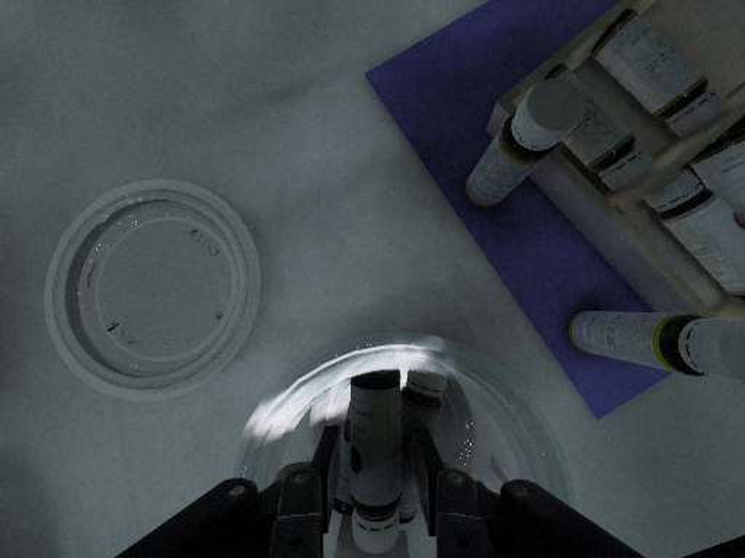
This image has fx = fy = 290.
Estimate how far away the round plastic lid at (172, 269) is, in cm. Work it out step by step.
Real span ≈ 13.4 cm
Edges: (72, 370), (232, 210)
Apparent span = √((232 − 72)² + (370 − 210)²) = 226 px
Depth = focal length × real span / apparent span = 290 × 13.4 / 226 = 17.2 cm
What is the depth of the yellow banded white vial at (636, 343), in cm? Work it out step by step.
Real span ≈ 2.3 cm
Edges: (635, 363), (638, 312)
Apparent span = √((638 − 635)² + (363 − 312)²) = 51 px
Depth = focal length × real span / apparent span = 290 × 2.3 / 51 = 13.1 cm
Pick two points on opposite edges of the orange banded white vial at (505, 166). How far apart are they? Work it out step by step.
Real span ≈ 2.3 cm
Edges: (486, 152), (523, 179)
Apparent span = √((523 − 486)² + (179 − 152)²) = 46 px
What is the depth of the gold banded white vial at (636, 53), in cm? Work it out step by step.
Real span ≈ 6.3 cm
Edges: (608, 27), (688, 104)
Apparent span = √((688 − 608)² + (104 − 27)²) = 111 px
Depth = focal length × real span / apparent span = 290 × 6.3 / 111 = 16.5 cm
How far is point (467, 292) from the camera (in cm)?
17.8
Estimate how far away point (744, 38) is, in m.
0.184
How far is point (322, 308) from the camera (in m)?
0.180
